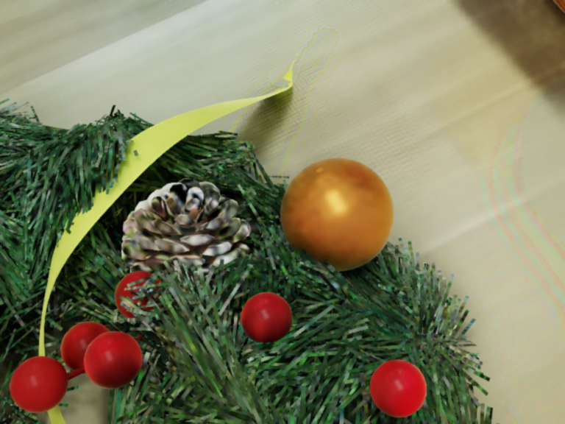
Question: Depth of the spot at pixel (398, 190) minus depth of the small gold ball ornament at (341, 226)?
Options: 8.7 cm | 16.9 cm
Answer: 8.7 cm

Question: What distance separates the spot at pixel (168, 63) from the camera?
Options: 18.0 cm | 106.6 cm | 58.9 cm | 32.6 cm
Answer: 32.6 cm

Question: Estimate depth: the spot at pixel (472, 193).
Options: 28.4 cm | 57.3 cm
Answer: 28.4 cm

Question: How much distance separates the camera from the spot at pixel (14, 99)?
Options: 18.0 cm | 32.5 cm | 58.6 cm
Answer: 32.5 cm

Question: Compute the depth of the spot at pixel (520, 283) in camera coordinates.
Options: 8.9 cm | 15.4 cm | 26.6 cm | 5.1 cm
Answer: 26.6 cm

Question: How far away does the spot at pixel (13, 417) sit from the point where this was shot?
Options: 13.5 cm | 3.6 cm | 26.2 cm | 6.9 cm
Answer: 26.2 cm

Question: Find the depth of the spot at pixel (467, 127).
Options: 61.5 cm | 29.7 cm | 127.5 cm
Answer: 29.7 cm

Question: Now find how far the small gold ball ornament at (341, 226) is from the spot at pixel (472, 193).
Options: 102.9 cm | 10.7 cm | 22.8 cm | 48.4 cm
Answer: 10.7 cm

